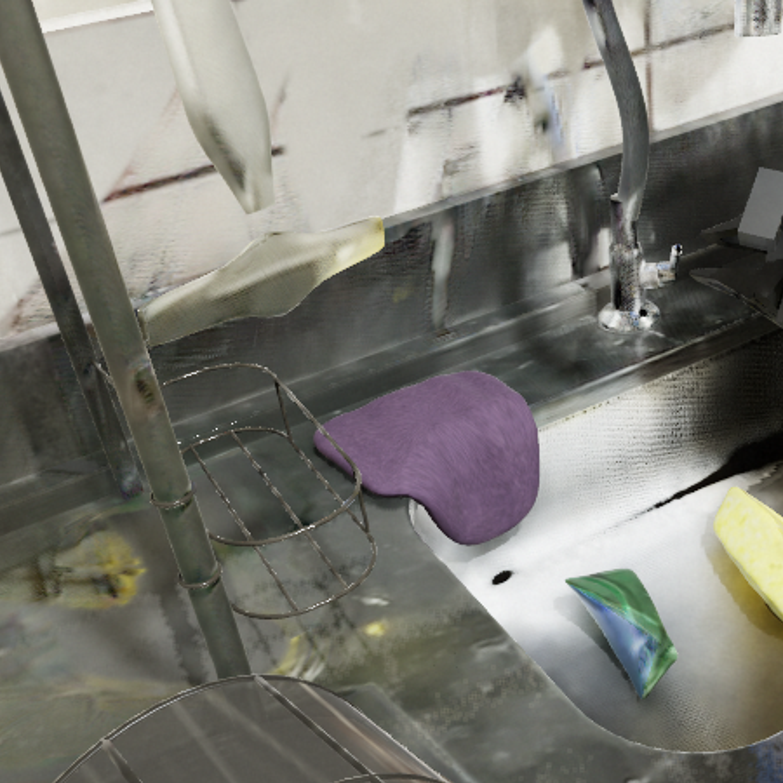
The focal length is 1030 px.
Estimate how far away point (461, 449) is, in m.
0.70
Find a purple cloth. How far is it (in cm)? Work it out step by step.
Location: (406, 448)
Edge pixels: (412, 386), (481, 542)
Size in the image = √((481 - 412)² + (542 - 386)²) = 171 px
Physical size ≈ 12.5 cm
Distance = focal length × physical size / size in the image = 1030 × 12.5 / 171 = 75.3 cm
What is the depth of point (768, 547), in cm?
69.7
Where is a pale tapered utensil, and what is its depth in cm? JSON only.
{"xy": [227, 110], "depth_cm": 34.8}
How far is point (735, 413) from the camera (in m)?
0.85
